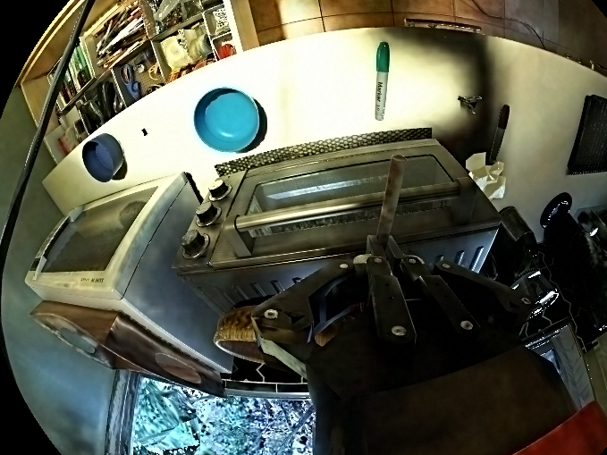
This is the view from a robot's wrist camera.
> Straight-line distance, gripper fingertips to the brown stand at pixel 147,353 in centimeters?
38.8
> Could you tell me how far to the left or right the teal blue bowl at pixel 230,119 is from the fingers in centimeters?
21.0 left
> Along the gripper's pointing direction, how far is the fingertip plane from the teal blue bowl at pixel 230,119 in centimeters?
26.0
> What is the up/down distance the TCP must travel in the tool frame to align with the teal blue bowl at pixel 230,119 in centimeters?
12.6 up
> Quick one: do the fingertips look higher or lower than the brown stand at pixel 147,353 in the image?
higher
